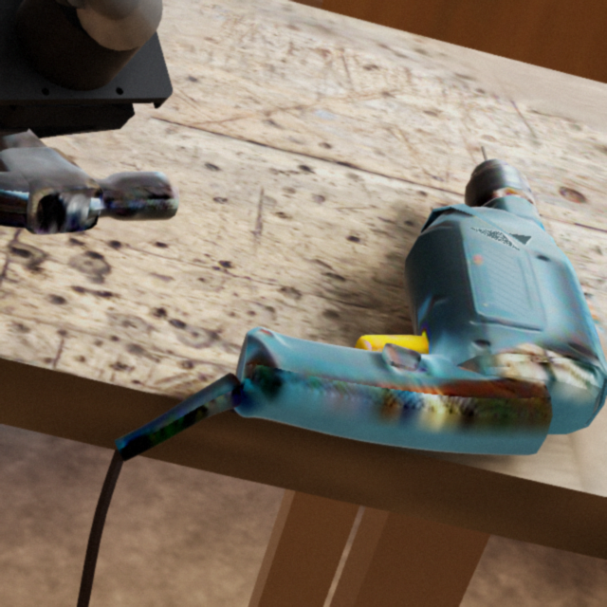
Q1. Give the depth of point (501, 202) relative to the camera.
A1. Maybe 34 inches.

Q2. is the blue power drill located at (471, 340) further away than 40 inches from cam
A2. No.

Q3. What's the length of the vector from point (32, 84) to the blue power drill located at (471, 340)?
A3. Around 10 inches.

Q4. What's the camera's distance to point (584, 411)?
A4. Somewhere near 28 inches.

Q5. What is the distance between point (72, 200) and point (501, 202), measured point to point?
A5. 12 inches

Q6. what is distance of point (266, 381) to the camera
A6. Estimated at 26 inches.

